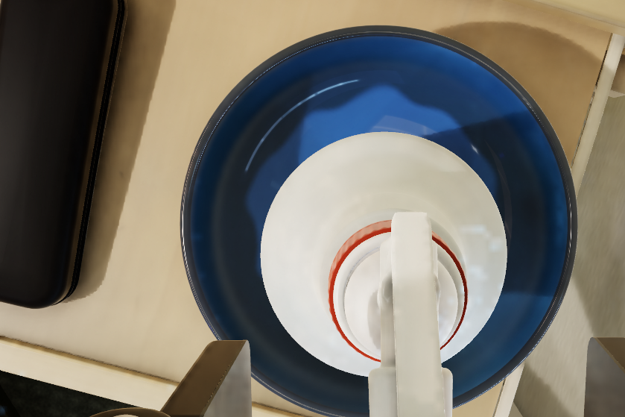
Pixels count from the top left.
### How far forward, along the gripper's axis, is the spot at pixel [258, 58] from the tips of the jaws?
0.307 m.

### Along the direction of approach, how far does the spot at pixel [336, 380] lie ahead of the tips?
0.254 m.

### For the fingers to point straight at the spot at pixel [258, 58], how much horizontal and vertical travel is needed?
0.072 m to the left, then 0.077 m up.

### Relative to where the hand is now, is the spot at pixel [336, 380] left or right?
Left.

